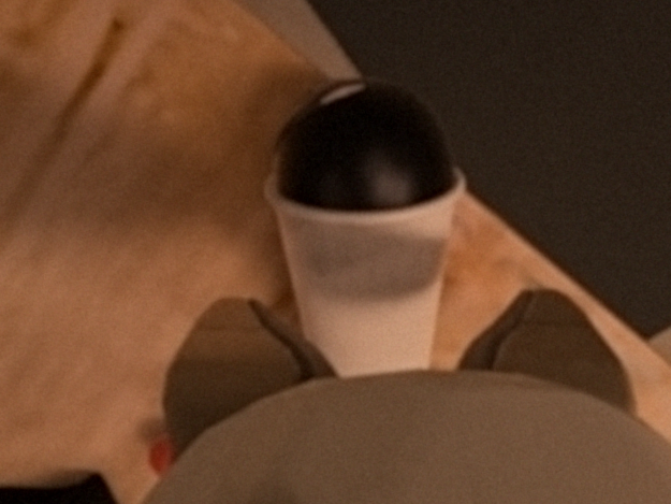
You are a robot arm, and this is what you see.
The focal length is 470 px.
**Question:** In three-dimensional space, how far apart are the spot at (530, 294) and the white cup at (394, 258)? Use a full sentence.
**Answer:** The Euclidean distance from the spot at (530, 294) to the white cup at (394, 258) measures 5.7 cm.

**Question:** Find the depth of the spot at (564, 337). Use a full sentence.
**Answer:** From the lens, the spot at (564, 337) is about 12.1 cm away.

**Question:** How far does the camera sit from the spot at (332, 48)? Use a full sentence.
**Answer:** The z-distance from the camera to the spot at (332, 48) is 67.2 cm.

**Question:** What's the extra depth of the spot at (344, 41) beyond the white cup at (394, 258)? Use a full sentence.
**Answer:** The spot at (344, 41) is more remote from the camera than the white cup at (394, 258) by 45.7 cm.

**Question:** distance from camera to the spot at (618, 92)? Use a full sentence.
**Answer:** The range from the camera to the spot at (618, 92) is 65.3 cm.

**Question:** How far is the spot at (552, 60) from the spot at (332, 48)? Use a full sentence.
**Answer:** In the real scene, the spot at (552, 60) and the spot at (332, 48) are separated by 31.4 cm, point to point.

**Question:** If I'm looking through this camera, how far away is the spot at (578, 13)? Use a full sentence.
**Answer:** The distance from the camera to the spot at (578, 13) is 61.9 cm.

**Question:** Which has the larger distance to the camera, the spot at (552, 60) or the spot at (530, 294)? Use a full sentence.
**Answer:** Out of the spot at (552, 60) and the spot at (530, 294), the one further from the camera is the spot at (552, 60).

